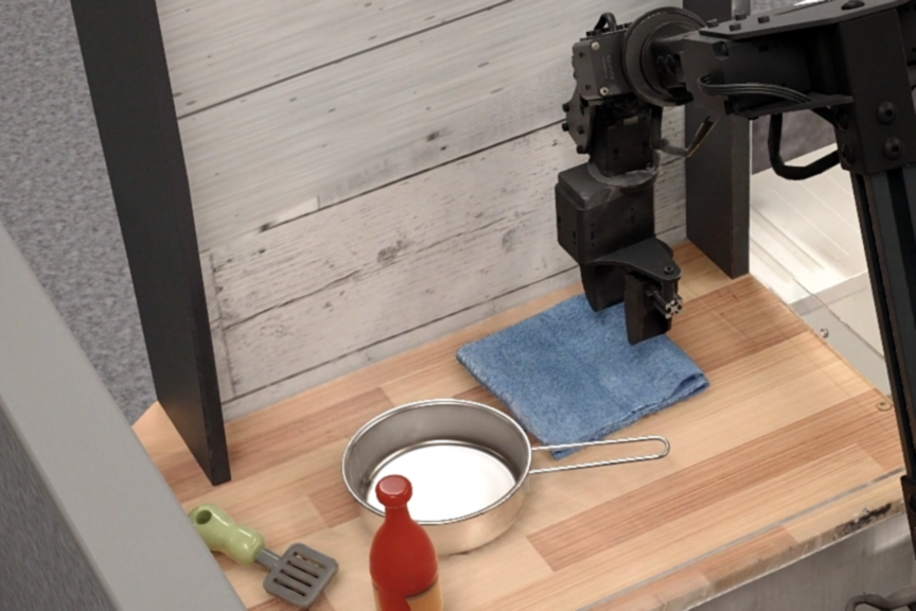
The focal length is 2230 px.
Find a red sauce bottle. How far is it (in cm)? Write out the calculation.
Location: (417, 574)
Edges: (370, 547), (431, 540)
Span in the image = √((431 − 370)² + (547 − 540)²) = 61 px
True span ≈ 3.0 cm
Depth = focal length × true span / span in the image = 2230 × 3.0 / 61 = 109.7 cm
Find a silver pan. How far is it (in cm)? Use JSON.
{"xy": [457, 485], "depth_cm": 120.7}
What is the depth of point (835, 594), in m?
1.223
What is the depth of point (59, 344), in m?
0.960
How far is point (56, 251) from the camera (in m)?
2.442
